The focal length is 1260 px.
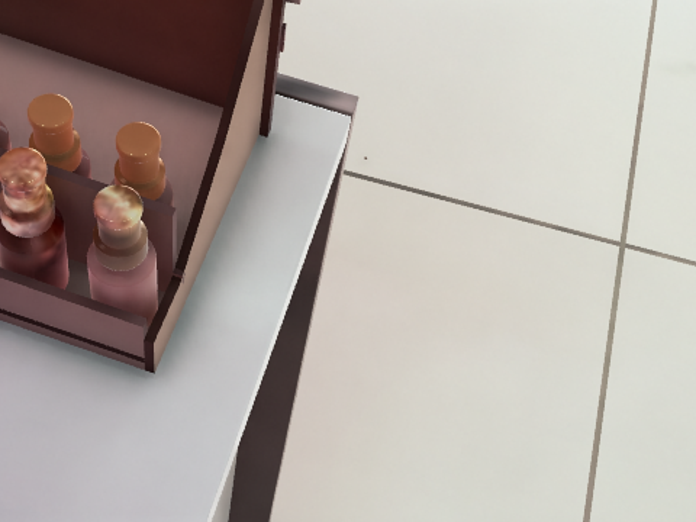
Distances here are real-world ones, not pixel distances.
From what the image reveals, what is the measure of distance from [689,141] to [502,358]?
0.385 metres

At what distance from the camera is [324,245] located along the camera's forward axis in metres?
0.506

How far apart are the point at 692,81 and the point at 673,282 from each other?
0.292 m

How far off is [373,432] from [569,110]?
0.480 meters

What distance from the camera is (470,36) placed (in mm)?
1501

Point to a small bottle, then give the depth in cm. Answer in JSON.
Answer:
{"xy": [25, 197], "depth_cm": 32.9}

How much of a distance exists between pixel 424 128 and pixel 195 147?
1028 millimetres

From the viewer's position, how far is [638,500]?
3.979ft

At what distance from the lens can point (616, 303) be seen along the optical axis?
132.8 cm

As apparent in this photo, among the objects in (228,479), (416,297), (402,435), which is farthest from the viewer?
(416,297)

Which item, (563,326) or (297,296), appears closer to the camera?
(297,296)

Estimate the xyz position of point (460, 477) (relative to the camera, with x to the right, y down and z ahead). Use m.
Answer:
(0.108, 0.208, 1.202)

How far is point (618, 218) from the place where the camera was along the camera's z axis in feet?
4.552

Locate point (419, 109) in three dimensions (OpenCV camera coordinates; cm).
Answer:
(8.2, -17.3, 143.3)

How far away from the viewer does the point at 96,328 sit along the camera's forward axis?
0.357 meters

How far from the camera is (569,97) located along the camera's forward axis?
1470 millimetres

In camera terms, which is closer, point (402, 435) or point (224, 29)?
point (224, 29)

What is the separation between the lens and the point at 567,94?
1.472 m
